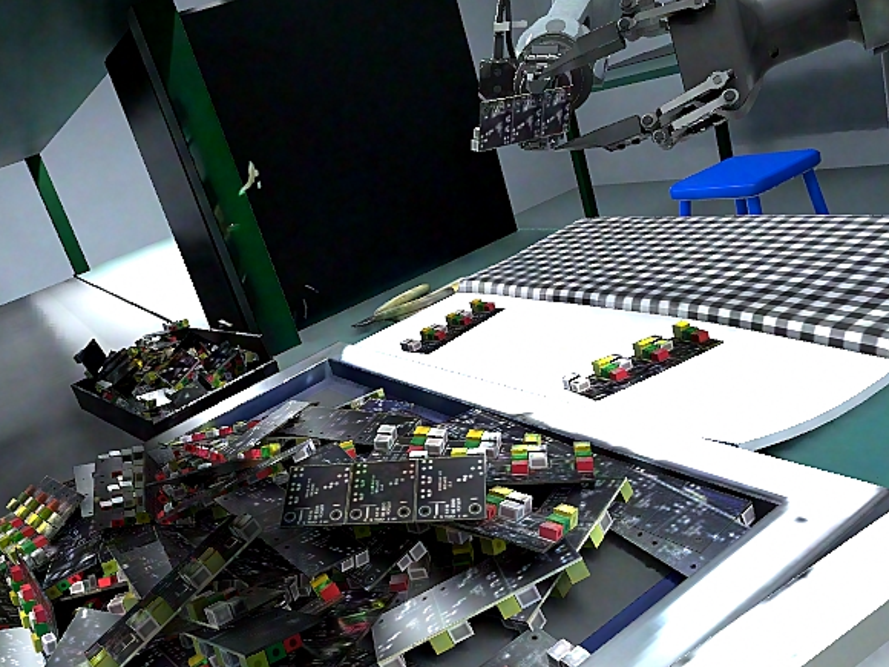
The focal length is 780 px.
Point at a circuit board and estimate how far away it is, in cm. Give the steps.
Pixel: (307, 497)
Endpoints: (285, 496), (349, 496)
Size in the image = 349 − 285 = 64 px
True size ≈ 3.5 cm
Depth = focal length × true size / size in the image = 780 × 3.5 / 64 = 42.7 cm
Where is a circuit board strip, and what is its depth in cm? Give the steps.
Pixel: (511, 120)
Endpoints: (518, 95), (526, 141)
Size in the image = √((526 − 518)² + (141 − 95)²) = 47 px
True size ≈ 4.0 cm
Depth = focal length × true size / size in the image = 780 × 4.0 / 47 = 66.4 cm
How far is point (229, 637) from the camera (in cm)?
36.0
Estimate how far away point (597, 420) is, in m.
0.477
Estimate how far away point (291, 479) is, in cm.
42.7
